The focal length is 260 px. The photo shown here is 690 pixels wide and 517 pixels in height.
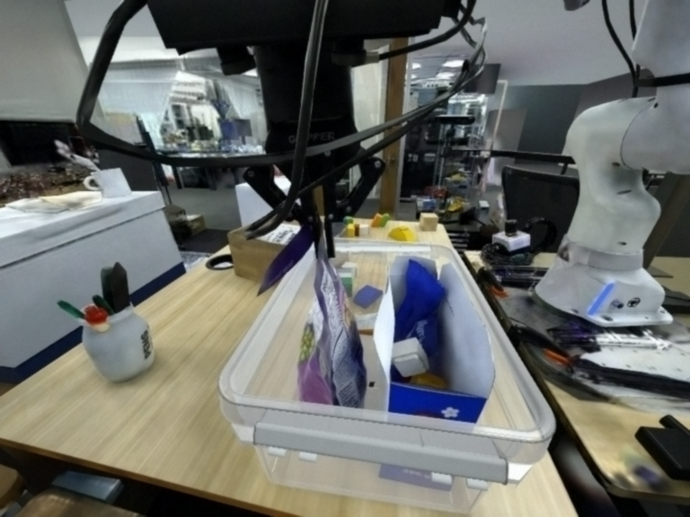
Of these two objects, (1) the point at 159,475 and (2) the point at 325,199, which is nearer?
(2) the point at 325,199

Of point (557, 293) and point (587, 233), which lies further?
point (557, 293)

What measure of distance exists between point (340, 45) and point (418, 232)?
31.79 inches

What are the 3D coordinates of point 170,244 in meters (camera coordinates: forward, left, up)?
(0.900, 0.604, 0.048)

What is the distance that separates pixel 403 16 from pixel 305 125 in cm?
7.3

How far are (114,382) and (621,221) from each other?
2.726 feet

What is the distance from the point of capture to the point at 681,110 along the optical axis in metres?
0.36

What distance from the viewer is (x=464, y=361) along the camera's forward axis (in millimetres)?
243

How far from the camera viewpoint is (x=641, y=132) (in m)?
0.40

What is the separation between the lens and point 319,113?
0.626 feet

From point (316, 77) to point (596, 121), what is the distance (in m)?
0.56

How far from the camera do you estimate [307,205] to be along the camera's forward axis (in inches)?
9.45

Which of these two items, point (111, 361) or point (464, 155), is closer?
point (111, 361)

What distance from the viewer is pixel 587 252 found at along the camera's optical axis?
49.3cm

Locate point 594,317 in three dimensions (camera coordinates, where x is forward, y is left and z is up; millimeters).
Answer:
(507, -486, -115)

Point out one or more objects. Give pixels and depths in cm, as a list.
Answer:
- white block (402, 357): 27.7 cm
- white jar (106, 355): 33.3 cm
- black pointed stick (117, 291): 33.4 cm

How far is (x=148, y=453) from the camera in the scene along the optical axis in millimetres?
283

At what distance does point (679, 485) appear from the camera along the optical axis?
32.0 centimetres
